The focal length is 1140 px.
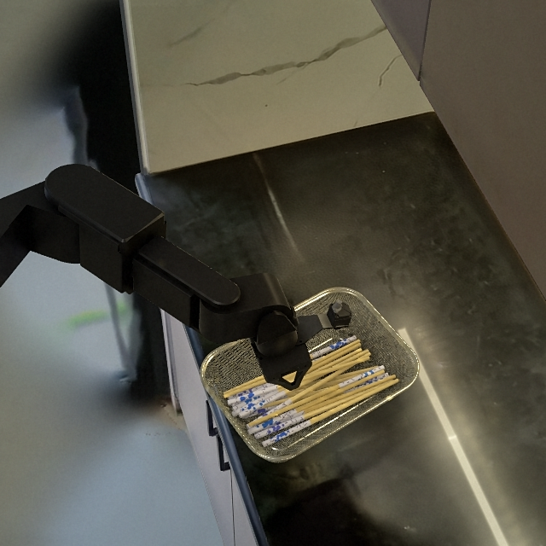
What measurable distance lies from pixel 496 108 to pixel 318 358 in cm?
70.1

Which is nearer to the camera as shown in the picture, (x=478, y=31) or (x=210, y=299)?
(x=478, y=31)

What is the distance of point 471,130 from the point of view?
3.915ft

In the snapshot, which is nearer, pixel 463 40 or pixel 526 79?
pixel 526 79

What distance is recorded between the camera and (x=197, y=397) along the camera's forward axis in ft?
7.150

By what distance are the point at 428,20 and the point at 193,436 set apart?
55.80 inches

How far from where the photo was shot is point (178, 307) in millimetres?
1454

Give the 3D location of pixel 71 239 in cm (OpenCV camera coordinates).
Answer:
(-26.8, -4.5, 151.3)

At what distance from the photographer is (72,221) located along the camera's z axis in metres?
1.490

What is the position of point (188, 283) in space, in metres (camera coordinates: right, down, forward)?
(-0.106, 0.013, 1.425)

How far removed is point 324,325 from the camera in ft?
4.996

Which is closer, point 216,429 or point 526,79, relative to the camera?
point 526,79

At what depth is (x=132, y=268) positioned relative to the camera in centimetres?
147.9

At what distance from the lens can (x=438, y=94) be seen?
126.0 centimetres

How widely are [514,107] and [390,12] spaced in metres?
0.318

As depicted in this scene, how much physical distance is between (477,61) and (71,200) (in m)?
0.589

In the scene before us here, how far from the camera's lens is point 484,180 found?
1.193m

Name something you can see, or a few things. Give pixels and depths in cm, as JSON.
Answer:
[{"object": "chopstick", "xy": [327, 392], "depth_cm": 169.0}, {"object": "metal mesh basket", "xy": [249, 441], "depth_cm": 159.4}]
